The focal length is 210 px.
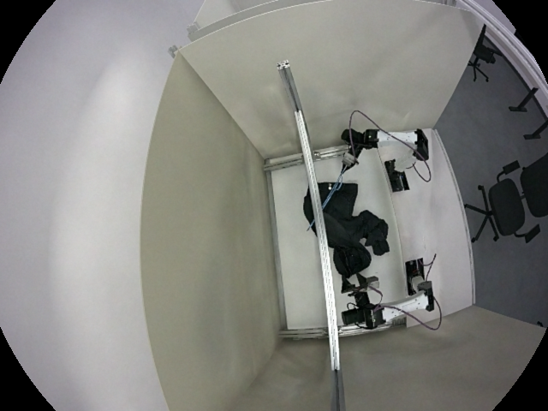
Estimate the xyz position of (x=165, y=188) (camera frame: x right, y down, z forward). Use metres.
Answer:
(-0.268, -0.041, 0.462)

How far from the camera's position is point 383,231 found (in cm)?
101.8

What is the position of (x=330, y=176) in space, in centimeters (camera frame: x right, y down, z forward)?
(34.2, -17.5, 122.1)

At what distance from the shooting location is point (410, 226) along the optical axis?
1001 millimetres

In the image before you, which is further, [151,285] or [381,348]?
[381,348]

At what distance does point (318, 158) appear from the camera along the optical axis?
1234mm

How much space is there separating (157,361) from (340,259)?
3.273ft

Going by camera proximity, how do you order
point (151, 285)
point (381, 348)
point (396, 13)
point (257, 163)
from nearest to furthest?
1. point (151, 285)
2. point (396, 13)
3. point (381, 348)
4. point (257, 163)

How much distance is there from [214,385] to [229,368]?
100 millimetres

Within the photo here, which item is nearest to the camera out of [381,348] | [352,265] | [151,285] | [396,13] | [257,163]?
[151,285]

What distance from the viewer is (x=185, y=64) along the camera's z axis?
1.916 feet

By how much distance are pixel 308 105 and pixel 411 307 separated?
983 mm

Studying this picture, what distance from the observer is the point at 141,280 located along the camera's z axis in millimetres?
336

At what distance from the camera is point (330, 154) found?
1210mm

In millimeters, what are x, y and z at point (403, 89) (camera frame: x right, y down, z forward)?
(648, -579, 774)

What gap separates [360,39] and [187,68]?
649 millimetres

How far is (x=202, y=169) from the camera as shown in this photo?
64.7 cm

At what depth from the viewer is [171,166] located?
1.623ft

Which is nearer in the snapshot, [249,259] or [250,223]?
[249,259]

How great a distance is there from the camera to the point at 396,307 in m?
0.568

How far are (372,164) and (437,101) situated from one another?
588 mm

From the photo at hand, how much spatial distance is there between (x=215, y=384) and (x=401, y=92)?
55.80 inches

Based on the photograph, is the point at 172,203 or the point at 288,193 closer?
the point at 172,203
